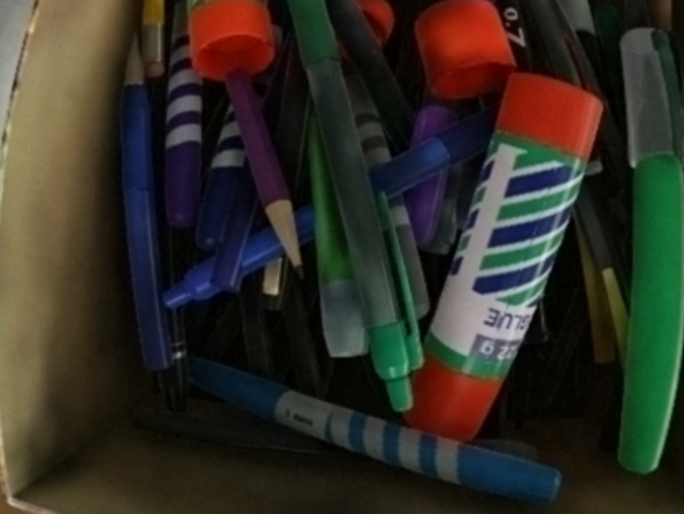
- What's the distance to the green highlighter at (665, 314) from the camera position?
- 10.1 centimeters
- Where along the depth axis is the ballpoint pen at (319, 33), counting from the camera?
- 12.0 centimeters
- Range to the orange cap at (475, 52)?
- 11.2 centimeters
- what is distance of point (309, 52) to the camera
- 12.0 centimeters
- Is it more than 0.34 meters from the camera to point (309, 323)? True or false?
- False
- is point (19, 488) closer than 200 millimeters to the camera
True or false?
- True
